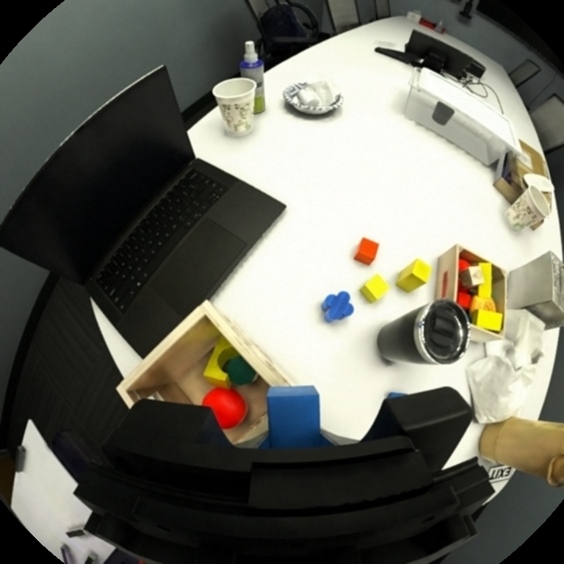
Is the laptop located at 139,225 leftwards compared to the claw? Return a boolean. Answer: true
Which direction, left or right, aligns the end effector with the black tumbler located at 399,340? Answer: Right, I think.
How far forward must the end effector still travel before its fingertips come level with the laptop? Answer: 297mm.
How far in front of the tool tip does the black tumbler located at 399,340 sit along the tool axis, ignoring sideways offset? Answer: Around 127mm to go.
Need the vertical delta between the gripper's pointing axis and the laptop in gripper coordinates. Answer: Should be 126mm up.
